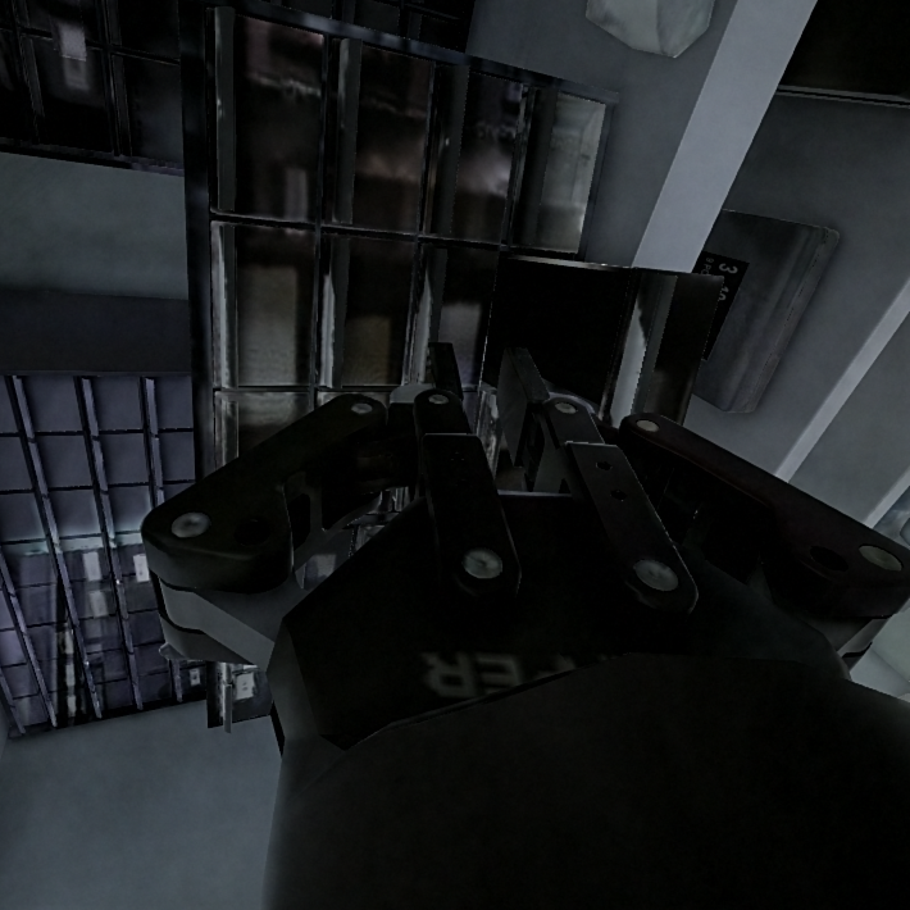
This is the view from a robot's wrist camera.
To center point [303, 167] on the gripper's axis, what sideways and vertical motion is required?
Left: 6.3 cm, then up: 5.5 cm.
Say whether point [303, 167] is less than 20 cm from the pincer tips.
Yes.
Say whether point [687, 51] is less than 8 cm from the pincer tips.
No.
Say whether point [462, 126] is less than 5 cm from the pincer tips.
No.
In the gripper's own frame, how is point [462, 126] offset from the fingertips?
Right: 0.2 cm, then up: 6.9 cm, then forward: 9.2 cm.
